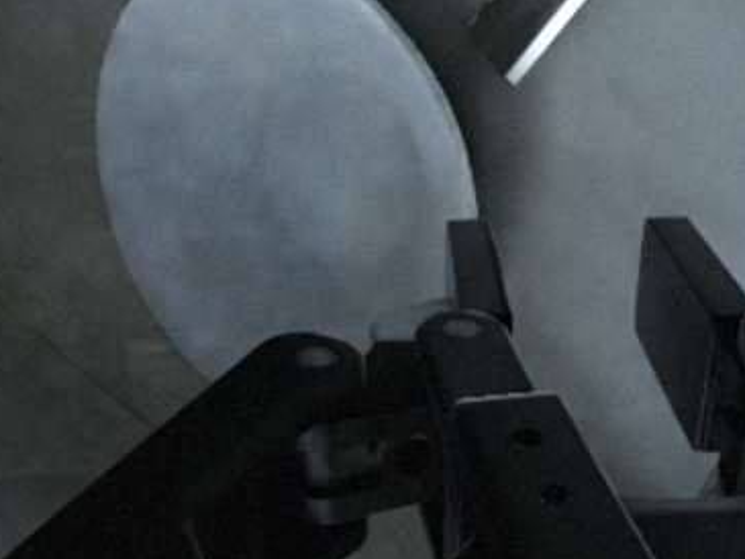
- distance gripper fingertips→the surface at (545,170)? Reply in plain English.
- 8.9 cm from the fingertips.
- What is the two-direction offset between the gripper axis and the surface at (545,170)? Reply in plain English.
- To center the surface at (545,170) on the tool axis, the gripper moves 1.2 cm to the right and 1.2 cm down.
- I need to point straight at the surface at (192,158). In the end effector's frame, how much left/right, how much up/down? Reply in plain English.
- Go 8.9 cm to the left and 2.8 cm down.
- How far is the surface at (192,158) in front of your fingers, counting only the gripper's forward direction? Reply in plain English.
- 14.5 cm or so.
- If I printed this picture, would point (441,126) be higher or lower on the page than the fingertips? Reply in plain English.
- Point (441,126) is higher in the picture.
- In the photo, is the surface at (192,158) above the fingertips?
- Yes.
